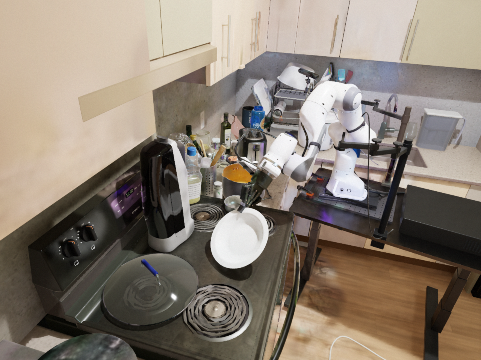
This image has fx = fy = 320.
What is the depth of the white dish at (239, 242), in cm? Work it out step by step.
Actual size ≈ 23.5 cm
Edge pixels: (216, 261), (262, 215)
Size in pixels = √((262 - 216)² + (261 - 215)²) = 65 px
Distance from the camera = focal length × actual size / size in pixels = 320 × 23.5 / 65 = 115.7 cm
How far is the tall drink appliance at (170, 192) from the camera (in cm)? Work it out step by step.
Actual size ≈ 17.4 cm
Edge pixels: (141, 196), (188, 190)
Size in pixels = √((188 - 141)² + (196 - 190)²) = 47 px
Distance from the camera = focal length × actual size / size in pixels = 320 × 17.4 / 47 = 118.5 cm
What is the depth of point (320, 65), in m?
2.467
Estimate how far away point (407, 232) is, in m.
1.560
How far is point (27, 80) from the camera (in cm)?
47.4
